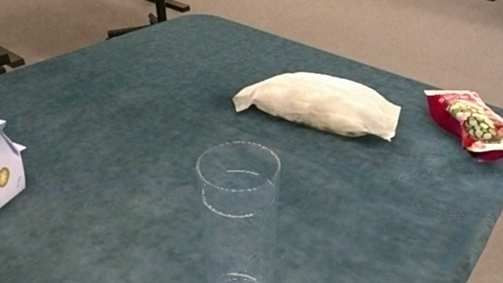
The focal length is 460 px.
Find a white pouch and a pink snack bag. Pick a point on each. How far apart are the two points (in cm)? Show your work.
White pouch: pixel (293, 93), depth ≈ 59.2 cm
Pink snack bag: pixel (487, 141), depth ≈ 51.9 cm
Difference across the image ≈ 22.8 cm
Depth difference = 59.2 − 51.9 = 7.3 cm
Distance = √(difference across the image² + depth difference²) = √(22.8² + 7.3²) = 23.9 cm
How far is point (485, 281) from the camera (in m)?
1.365
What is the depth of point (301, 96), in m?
0.587
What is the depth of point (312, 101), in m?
0.581
